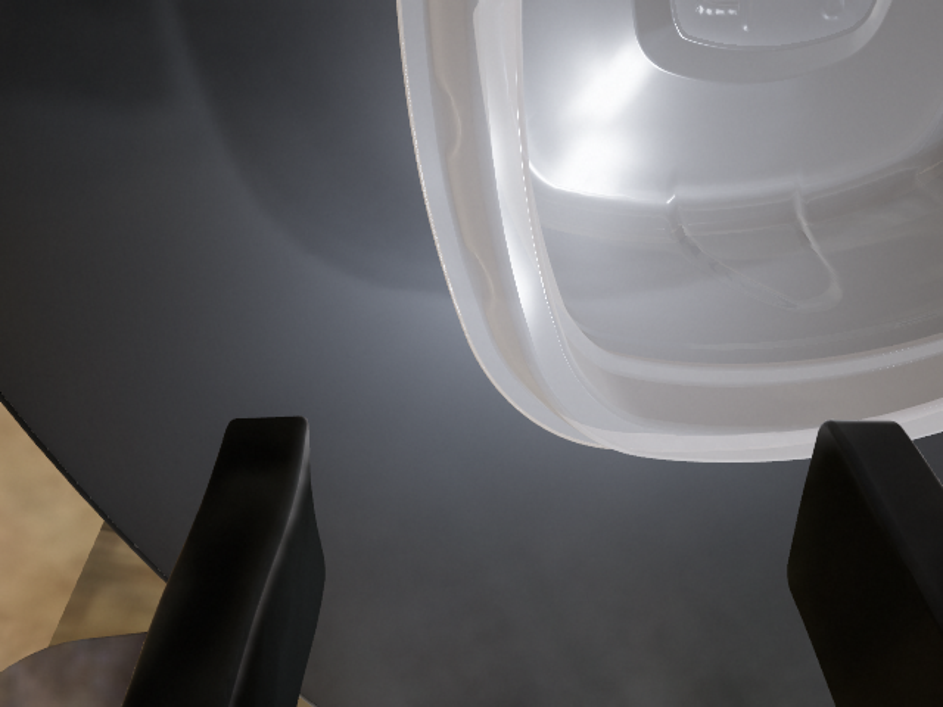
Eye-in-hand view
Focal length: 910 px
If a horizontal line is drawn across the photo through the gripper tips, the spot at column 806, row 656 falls below it.
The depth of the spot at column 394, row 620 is 226 millimetres.
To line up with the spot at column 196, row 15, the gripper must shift left.
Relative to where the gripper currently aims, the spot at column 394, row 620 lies 28 millimetres left and 112 millimetres down.
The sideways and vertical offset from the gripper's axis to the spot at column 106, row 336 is 75 millimetres left and 22 millimetres down.
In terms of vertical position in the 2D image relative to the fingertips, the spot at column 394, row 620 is further down.
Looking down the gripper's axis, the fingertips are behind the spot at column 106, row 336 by 71 millimetres.
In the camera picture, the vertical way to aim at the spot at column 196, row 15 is up.
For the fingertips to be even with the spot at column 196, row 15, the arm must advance 80 millimetres.
